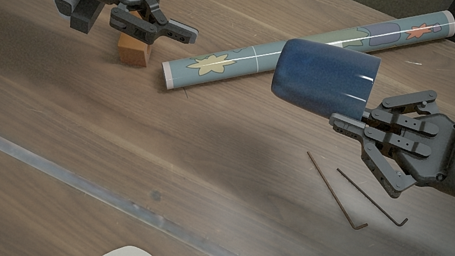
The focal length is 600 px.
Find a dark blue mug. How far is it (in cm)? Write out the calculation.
Position in the image: (342, 90)
Edge pixels: (277, 62), (369, 93)
Size in pixels = √((369 - 277)² + (93 - 62)²) = 97 px
Physical size ≈ 10.4 cm
Distance from the camera = focal length · physical size / size in pixels = 600 · 10.4 / 97 = 64.3 cm
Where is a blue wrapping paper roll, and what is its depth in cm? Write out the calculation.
Position in the image: (401, 29)
Edge pixels: (373, 23), (378, 50)
Size in pixels = √((378 - 373)² + (50 - 23)²) = 27 px
Physical size ≈ 4.1 cm
Distance from the camera = focal length · physical size / size in pixels = 600 · 4.1 / 27 = 91.1 cm
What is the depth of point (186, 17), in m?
0.983
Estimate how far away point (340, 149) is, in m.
0.879
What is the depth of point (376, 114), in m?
0.649
